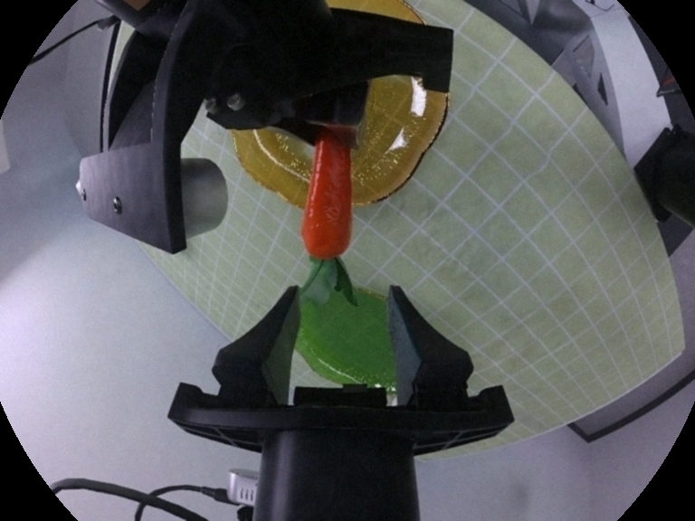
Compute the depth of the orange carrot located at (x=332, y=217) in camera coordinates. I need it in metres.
About 0.17 metres.
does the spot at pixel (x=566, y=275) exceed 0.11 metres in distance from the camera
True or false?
true
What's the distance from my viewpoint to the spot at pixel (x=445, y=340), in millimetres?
It's roughly 102 millimetres from the lens.
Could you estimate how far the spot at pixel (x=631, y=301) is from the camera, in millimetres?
194 millimetres or so.
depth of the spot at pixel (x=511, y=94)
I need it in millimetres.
About 172 millimetres.
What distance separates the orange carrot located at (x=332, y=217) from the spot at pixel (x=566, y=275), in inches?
The distance is about 11 inches.
